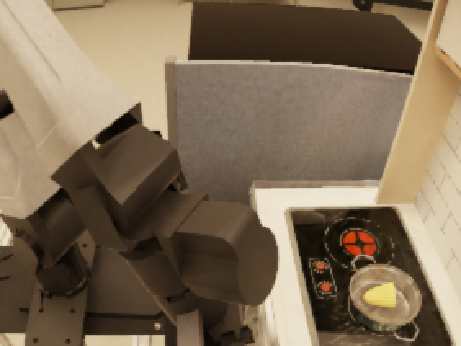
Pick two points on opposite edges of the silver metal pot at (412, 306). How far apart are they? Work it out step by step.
True size ≈ 9.7 cm
Edges: (349, 284), (418, 310)
Apparent size = √((418 - 349)² + (310 - 284)²) = 74 px
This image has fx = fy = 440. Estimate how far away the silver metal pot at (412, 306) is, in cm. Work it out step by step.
Distance from the camera = focal length × true size / apparent size = 440 × 9.7 / 74 = 57.7 cm
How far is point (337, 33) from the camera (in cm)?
91.9
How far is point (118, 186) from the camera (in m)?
0.27
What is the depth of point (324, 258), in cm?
61.7
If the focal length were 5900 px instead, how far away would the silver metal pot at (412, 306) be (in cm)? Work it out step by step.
Distance from the camera = focal length × true size / apparent size = 5900 × 9.7 / 74 = 773.4 cm
